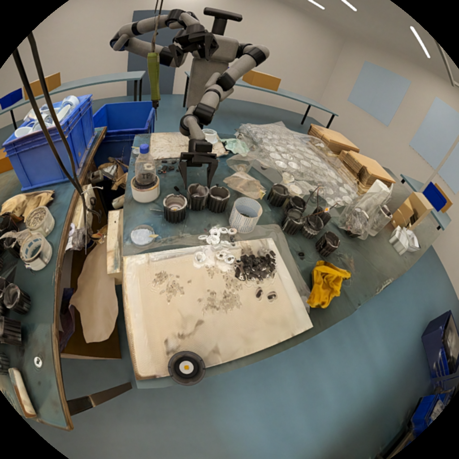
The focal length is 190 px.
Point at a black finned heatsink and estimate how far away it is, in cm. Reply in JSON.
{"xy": [201, 193], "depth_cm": 55.1}
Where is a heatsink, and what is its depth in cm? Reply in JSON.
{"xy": [25, 303], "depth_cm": 23.9}
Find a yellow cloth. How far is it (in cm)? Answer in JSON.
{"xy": [334, 276], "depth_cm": 43.4}
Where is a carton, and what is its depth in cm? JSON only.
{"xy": [406, 217], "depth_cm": 71.9}
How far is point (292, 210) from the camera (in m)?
0.56
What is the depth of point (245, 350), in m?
0.33
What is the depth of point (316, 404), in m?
0.75
